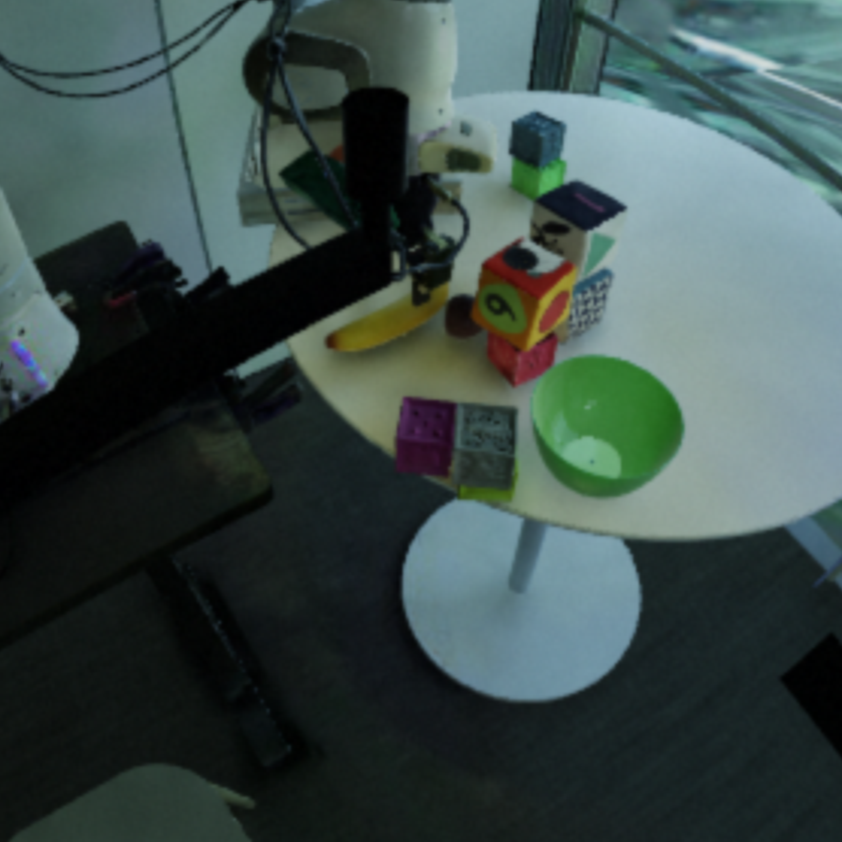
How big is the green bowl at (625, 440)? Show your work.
Actual span ≈ 15.0 cm
Opposite edges: (548, 369), (653, 474)
Span in pixels = √((653 - 548)² + (474 - 369)²) = 148 px
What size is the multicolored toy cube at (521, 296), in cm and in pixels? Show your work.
Actual span ≈ 10.1 cm
Opposite edges: (500, 336), (545, 251)
Span in pixels = √((545 - 500)² + (336 - 251)²) = 96 px
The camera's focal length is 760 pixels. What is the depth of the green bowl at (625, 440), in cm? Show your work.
Distance = focal length × actual span / span in pixels = 760 × 15.0 / 148 = 77.0 cm
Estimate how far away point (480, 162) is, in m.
0.623
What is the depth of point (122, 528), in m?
0.723
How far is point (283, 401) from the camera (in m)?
0.930
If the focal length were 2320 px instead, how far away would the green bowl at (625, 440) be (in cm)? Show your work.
Distance = focal length × actual span / span in pixels = 2320 × 15.0 / 148 = 235.1 cm
